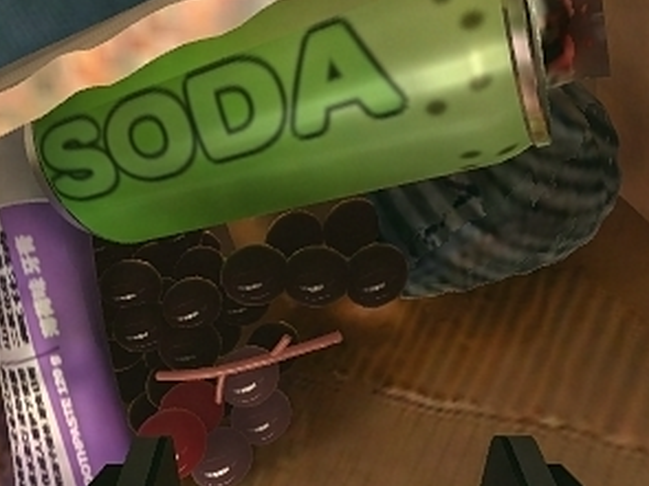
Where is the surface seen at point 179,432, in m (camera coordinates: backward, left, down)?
(-0.156, 0.040, 0.053)

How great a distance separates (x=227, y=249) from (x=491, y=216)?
0.12m

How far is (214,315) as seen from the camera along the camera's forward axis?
0.19m

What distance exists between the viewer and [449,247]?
0.18m

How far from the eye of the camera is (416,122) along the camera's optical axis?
0.12 m

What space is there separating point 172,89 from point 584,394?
0.448ft

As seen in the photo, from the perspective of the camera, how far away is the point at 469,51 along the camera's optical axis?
10.8 centimetres

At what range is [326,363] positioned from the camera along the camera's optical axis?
20.7 cm

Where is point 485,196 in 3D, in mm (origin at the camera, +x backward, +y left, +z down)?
(-173, -46, -13)

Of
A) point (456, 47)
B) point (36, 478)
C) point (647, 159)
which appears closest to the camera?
point (456, 47)

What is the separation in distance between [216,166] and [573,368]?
12.0 cm

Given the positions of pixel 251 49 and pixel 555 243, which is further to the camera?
pixel 555 243

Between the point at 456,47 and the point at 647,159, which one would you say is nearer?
the point at 456,47

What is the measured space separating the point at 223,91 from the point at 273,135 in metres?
0.01

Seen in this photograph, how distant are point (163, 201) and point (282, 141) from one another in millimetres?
39

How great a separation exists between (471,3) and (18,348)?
0.15 m

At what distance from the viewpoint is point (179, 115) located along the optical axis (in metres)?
0.13

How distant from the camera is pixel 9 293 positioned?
6.57 inches

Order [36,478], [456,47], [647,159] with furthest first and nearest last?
[647,159] → [36,478] → [456,47]

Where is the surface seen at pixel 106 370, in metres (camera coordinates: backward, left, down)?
(-0.170, 0.066, 0.038)

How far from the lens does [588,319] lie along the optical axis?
0.19 m

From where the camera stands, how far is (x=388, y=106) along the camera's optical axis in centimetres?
11.6

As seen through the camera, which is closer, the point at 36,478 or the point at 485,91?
the point at 485,91
